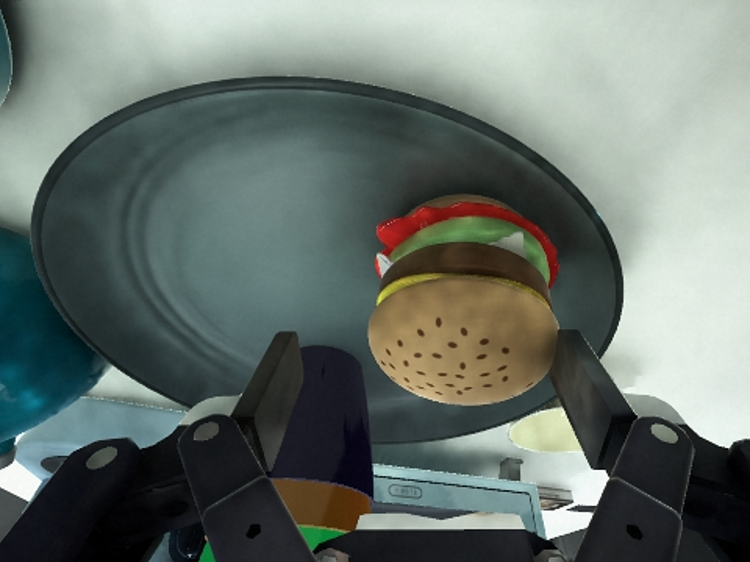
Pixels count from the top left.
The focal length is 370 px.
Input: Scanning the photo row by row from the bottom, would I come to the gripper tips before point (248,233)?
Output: Yes
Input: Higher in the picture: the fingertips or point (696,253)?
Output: Point (696,253)
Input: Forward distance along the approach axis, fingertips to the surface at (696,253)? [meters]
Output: ~0.053 meters
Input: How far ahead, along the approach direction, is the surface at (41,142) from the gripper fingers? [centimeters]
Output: ~3.8 centimeters
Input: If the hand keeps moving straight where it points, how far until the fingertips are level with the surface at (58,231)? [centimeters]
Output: ~1.4 centimeters
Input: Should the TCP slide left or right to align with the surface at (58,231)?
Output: Left
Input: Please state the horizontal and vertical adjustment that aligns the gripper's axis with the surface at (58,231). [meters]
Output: Left 0.134 meters, up 0.034 meters
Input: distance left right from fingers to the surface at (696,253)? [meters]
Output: Right 0.133 meters
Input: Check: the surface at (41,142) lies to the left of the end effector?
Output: Yes
